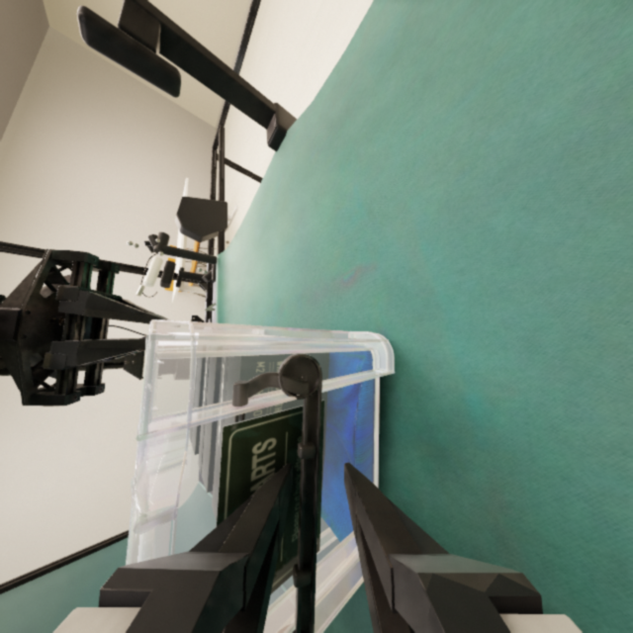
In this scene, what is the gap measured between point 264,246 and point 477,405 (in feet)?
1.343

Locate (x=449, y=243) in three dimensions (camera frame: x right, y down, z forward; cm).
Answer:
(9.8, -5.4, 14.9)

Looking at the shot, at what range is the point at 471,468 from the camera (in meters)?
0.129

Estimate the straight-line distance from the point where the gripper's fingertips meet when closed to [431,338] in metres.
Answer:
0.124

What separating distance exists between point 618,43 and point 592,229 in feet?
0.300

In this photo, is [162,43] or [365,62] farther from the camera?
[162,43]

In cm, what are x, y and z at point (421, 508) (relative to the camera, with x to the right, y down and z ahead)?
(7.8, 14.2, 14.9)

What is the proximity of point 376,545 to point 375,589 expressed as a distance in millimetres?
21

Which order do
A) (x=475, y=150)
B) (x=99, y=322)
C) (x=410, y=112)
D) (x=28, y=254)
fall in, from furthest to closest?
1. (x=28, y=254)
2. (x=99, y=322)
3. (x=410, y=112)
4. (x=475, y=150)

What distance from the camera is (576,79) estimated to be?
10.8cm

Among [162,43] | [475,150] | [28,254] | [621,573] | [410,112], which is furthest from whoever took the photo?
[28,254]

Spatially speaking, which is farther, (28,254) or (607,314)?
(28,254)

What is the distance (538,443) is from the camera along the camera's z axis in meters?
0.108

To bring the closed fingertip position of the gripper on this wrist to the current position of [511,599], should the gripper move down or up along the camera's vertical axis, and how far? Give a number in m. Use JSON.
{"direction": "up", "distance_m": 0.035}

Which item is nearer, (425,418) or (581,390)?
(581,390)

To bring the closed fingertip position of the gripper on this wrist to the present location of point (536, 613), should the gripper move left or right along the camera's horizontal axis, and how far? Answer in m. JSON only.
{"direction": "right", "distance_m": 0.045}

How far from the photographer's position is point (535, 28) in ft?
0.402

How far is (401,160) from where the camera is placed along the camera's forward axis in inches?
7.34

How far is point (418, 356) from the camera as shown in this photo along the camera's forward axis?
0.523 feet

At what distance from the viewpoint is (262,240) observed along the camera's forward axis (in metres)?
0.428

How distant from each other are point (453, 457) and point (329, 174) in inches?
12.64

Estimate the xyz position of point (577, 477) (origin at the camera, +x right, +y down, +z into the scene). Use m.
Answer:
(0.126, 0.078, 0.097)

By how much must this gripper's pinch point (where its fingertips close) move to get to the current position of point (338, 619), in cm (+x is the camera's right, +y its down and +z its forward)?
(2.3, 20.5, 8.9)

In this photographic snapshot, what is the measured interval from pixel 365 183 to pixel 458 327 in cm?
17.6

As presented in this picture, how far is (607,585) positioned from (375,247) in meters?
0.228

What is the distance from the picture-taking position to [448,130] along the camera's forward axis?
156mm

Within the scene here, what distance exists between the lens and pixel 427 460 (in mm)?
148
